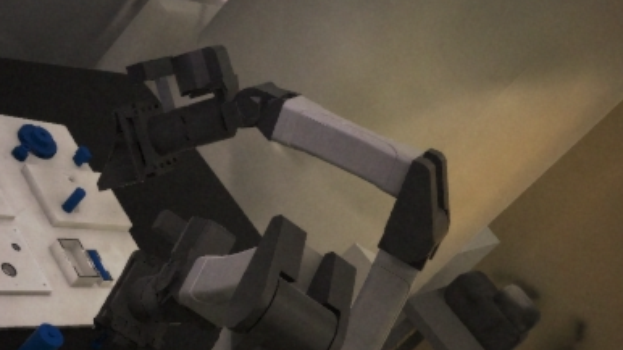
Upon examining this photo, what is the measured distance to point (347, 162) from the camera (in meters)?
1.44

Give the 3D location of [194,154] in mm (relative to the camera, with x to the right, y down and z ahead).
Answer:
(-206, -37, 2044)

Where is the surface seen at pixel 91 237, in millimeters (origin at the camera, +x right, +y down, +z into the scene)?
(-308, 88, 1624)

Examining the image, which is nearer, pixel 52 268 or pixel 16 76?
pixel 52 268

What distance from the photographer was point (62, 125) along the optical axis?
1.81 metres

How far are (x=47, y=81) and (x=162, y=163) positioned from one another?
429mm

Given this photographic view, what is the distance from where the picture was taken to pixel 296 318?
994 mm

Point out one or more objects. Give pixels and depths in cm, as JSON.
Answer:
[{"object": "large blue gear", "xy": [36, 136], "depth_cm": 167.7}]

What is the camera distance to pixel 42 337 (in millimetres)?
1313

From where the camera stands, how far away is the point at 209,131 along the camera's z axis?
58.62 inches

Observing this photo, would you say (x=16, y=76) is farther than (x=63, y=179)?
Yes

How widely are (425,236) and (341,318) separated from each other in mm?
392

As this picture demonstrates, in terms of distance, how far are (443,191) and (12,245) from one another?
54.8 cm

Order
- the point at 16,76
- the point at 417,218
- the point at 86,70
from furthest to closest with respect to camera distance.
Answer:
the point at 86,70, the point at 16,76, the point at 417,218

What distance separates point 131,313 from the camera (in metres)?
1.37

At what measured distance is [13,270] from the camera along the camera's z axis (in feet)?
4.72

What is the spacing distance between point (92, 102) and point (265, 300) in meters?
1.02

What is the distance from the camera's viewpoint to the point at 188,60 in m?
1.48
